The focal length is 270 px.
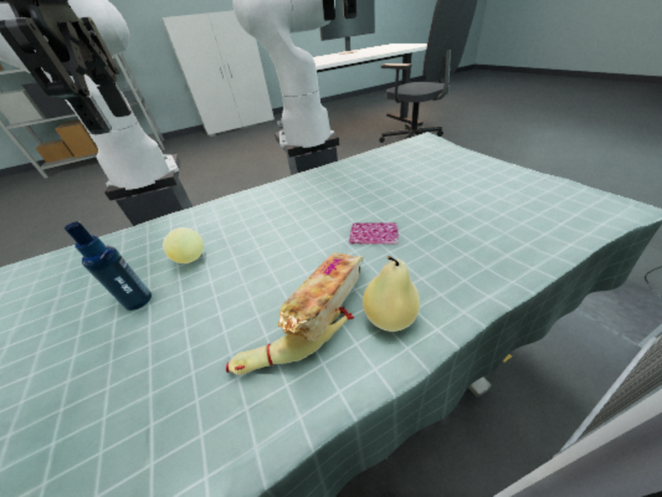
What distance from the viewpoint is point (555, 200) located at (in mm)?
520

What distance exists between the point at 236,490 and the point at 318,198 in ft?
1.676

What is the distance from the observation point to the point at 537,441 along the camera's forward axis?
2.600 ft

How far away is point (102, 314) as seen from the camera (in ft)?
1.392

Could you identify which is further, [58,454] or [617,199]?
[617,199]

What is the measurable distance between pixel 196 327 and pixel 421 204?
0.463 meters

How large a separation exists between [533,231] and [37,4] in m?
0.684

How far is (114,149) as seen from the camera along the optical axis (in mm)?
686

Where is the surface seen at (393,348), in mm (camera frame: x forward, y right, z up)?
(326, 75, -120)

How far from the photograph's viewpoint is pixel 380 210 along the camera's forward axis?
56.2 centimetres

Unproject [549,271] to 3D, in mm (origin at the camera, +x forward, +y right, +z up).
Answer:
(382, 313, -33)

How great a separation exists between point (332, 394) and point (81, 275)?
515 millimetres

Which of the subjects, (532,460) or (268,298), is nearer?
(268,298)

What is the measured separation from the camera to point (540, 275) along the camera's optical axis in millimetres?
379

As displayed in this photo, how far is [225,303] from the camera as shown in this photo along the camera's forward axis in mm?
415

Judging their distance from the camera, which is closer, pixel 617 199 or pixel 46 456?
pixel 46 456

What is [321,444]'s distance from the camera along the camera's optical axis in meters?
0.257
